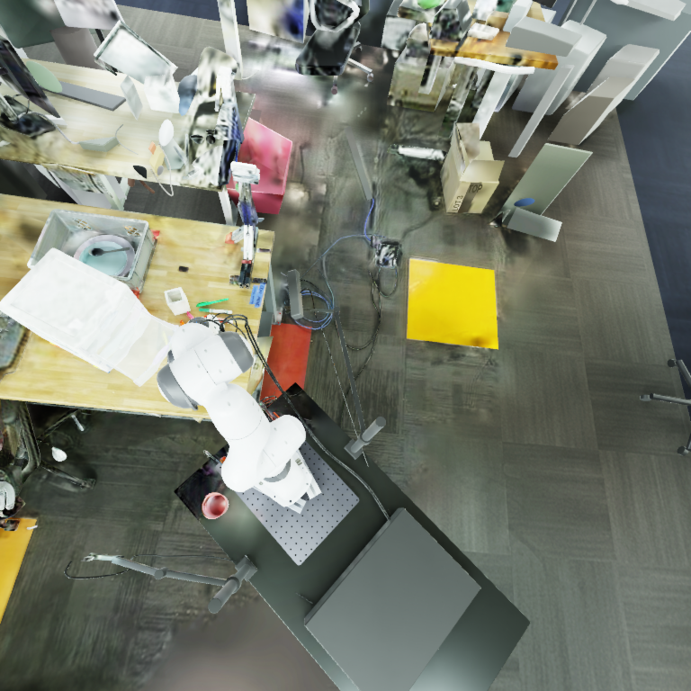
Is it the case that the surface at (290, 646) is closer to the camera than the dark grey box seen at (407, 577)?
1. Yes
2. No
2.
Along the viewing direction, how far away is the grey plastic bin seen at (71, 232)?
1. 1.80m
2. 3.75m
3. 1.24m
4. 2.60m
1.
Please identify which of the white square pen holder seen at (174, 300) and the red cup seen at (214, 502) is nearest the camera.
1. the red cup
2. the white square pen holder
1.
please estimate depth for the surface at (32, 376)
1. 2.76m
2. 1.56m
2.
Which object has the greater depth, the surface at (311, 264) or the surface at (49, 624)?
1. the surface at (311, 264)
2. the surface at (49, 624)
1.
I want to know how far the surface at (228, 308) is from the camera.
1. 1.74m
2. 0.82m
1.
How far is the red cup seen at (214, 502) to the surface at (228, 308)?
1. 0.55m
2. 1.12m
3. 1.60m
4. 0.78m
4.
